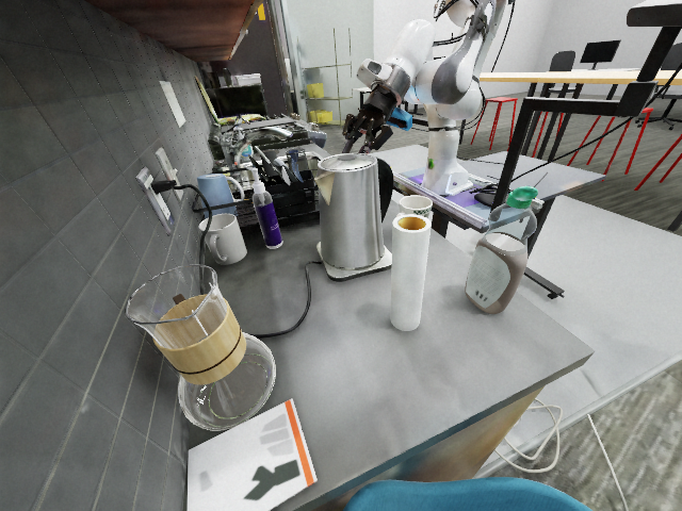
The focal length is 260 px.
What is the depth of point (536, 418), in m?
1.079
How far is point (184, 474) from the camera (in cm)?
31.6
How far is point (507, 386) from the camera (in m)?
0.371
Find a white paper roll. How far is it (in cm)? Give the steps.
Pixel: (409, 286)
Edge pixels: (391, 272), (425, 272)
Apparent span = 425 - 391 = 34 px
Physical span ≈ 5.0 cm
Depth = focal length · physical span / apparent span = 260 · 5.0 / 34 = 38.2 cm
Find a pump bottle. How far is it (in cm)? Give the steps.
Pixel: (265, 207)
Edge pixels: (253, 168), (275, 248)
Apparent span = √((275 - 253)² + (248 - 168)²) = 83 px
Physical span ≈ 21.1 cm
Depth = focal length · physical span / apparent span = 260 · 21.1 / 83 = 66.1 cm
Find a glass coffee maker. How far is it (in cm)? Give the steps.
Pixel: (222, 394)
Edge pixels: (162, 272), (249, 419)
Apparent span = √((249 - 162)² + (419 - 272)²) = 171 px
Physical span ≈ 21.7 cm
Depth = focal length · physical span / apparent span = 260 · 21.7 / 171 = 33.0 cm
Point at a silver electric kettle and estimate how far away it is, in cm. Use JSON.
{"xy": [342, 180], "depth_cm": 47.4}
